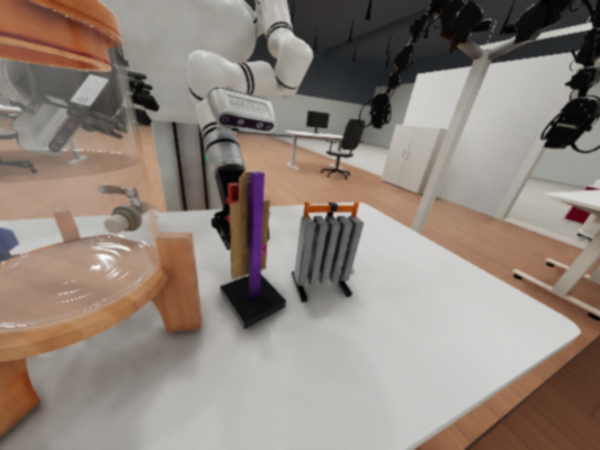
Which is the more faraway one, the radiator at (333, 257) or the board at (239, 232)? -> The radiator
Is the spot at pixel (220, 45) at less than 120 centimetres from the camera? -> Yes
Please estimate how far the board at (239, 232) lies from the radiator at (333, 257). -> 16.5 centimetres
